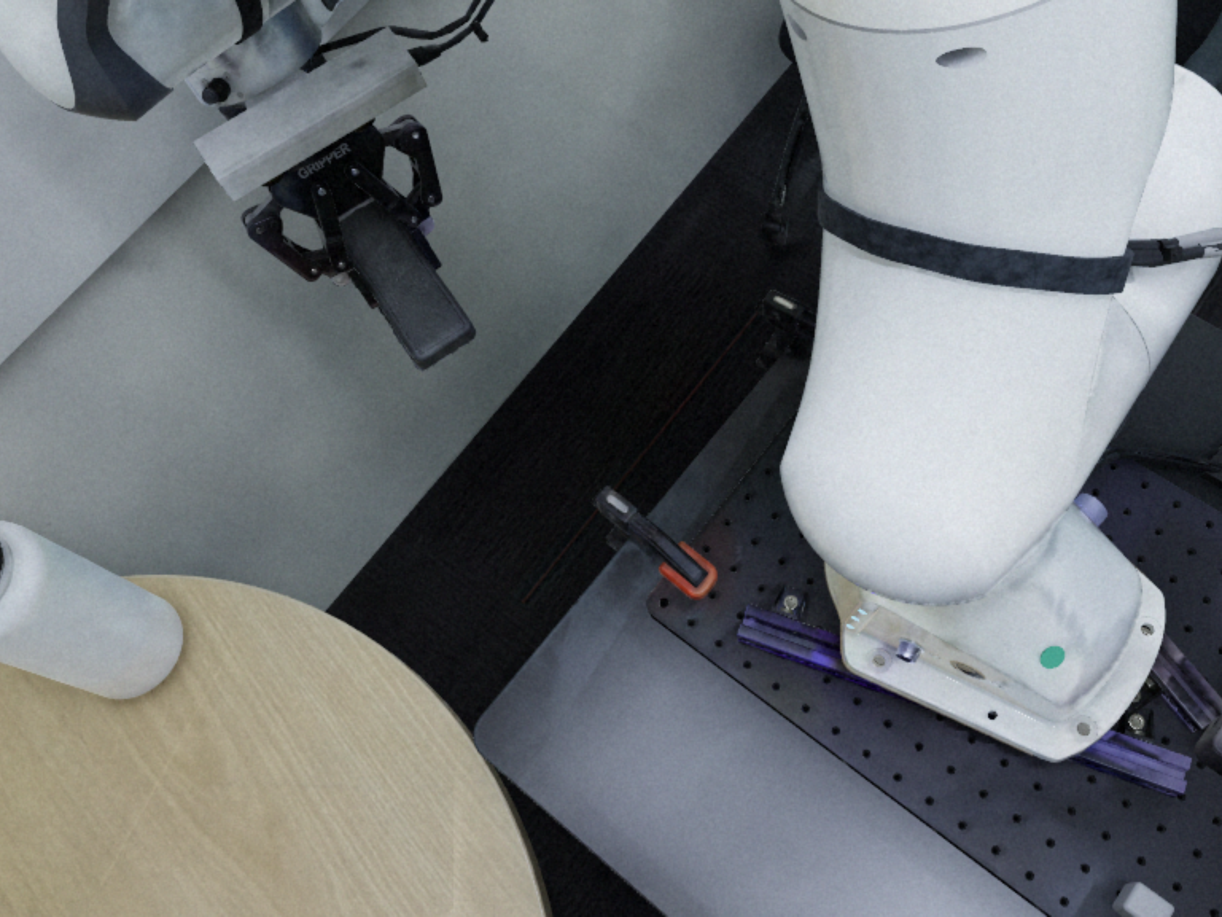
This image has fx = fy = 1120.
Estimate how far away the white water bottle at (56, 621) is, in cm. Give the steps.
Real size ≈ 8.8 cm
Edge pixels: (31, 671), (87, 560)
Size in the image = √((87 − 31)² + (671 − 560)²) = 124 px
Distance = focal length × real size / size in the image = 1120 × 8.8 / 124 = 79.5 cm
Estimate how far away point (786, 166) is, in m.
1.75
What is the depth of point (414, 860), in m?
0.86
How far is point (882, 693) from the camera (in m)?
0.77
